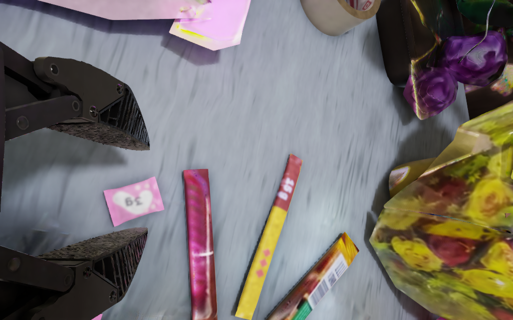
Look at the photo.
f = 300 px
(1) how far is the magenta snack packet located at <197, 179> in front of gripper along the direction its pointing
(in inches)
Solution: 2.6
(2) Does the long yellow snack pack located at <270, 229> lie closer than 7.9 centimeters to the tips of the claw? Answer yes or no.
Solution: No.
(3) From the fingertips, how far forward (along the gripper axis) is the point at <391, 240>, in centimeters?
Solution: 17.4
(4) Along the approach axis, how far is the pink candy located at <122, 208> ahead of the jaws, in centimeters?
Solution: 3.1
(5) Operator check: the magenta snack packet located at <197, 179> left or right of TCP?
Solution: right
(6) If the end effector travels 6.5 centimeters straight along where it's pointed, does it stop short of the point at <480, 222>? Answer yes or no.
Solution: Yes.
